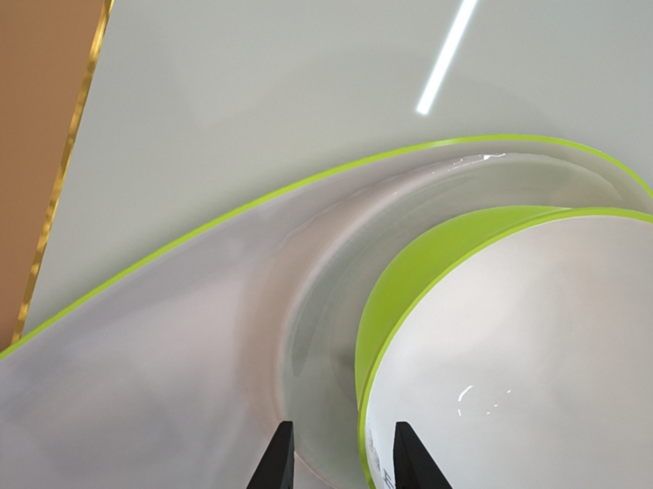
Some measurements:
When you look at this picture and think about how far things are from the camera, which would you say is nearer, pixel 175,395 or pixel 590,164?
pixel 590,164

Need depth of pixel 143,444 from the camera. In centimetres, please. Roughly is fine. Spell it out.
eighteen centimetres

Is the separation between pixel 546,197 and the camera under 7 centimetres? (yes/no)
no

the depth at pixel 203,365 (centimetres)? Roughly is fine. Spell it out.
eighteen centimetres

Not the pixel distance, the real one: how far is pixel 590,164 from pixel 546,197 (centimetres)? Roughly is fine. Spell it out.
two centimetres

Straight-line distance, pixel 456,318 to pixel 203,365 (centimetres)? Roughly is fine. Spell it out.
ten centimetres

